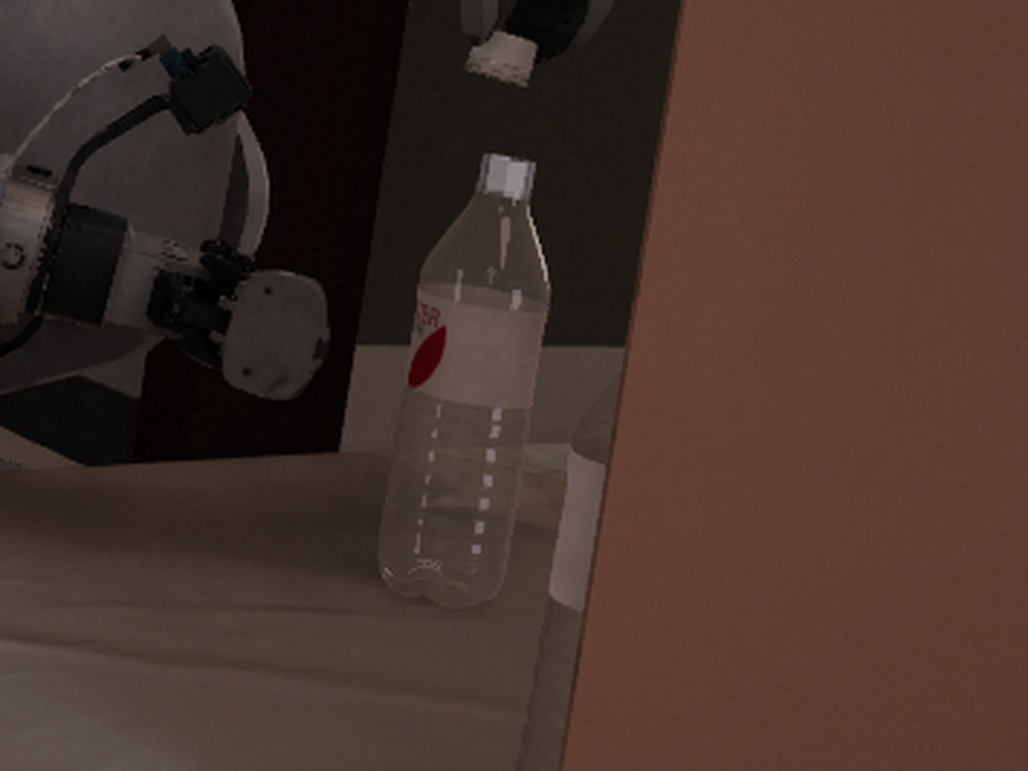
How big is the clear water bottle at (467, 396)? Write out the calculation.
Real size: about 22.3 cm
Edge pixels: (435, 602), (505, 157)
Size in the image = sqrt((505 - 435)^2 + (602 - 157)^2) = 450 px
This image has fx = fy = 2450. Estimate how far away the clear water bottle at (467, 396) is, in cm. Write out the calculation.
Depth = focal length * real size / size in the image = 2450 * 22.3 / 450 = 121.4 cm
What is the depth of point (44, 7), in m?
1.323
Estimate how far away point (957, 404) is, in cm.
79.7
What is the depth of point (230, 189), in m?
1.488
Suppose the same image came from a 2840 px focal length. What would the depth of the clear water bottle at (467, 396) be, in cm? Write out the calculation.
Depth = focal length * real size / size in the image = 2840 * 22.3 / 450 = 140.7 cm
